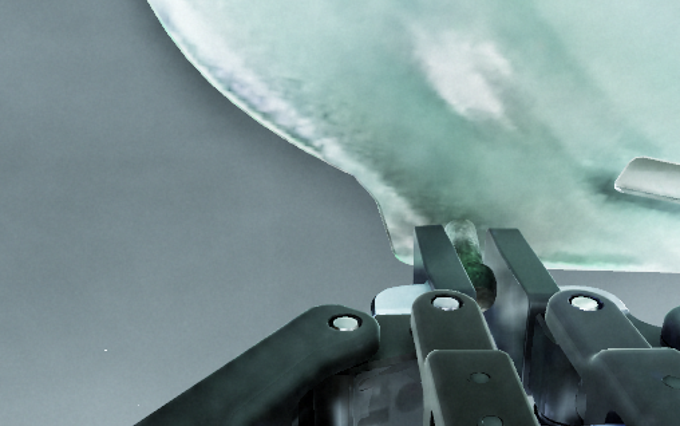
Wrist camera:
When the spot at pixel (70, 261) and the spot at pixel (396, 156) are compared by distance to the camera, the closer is the spot at pixel (396, 156).
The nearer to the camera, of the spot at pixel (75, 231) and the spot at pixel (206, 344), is the spot at pixel (75, 231).
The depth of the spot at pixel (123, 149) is 18.7 cm.
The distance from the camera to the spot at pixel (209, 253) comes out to 21.3 cm.
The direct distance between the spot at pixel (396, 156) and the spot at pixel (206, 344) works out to 11.4 cm.
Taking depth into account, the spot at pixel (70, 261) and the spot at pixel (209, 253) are 4.1 cm apart.
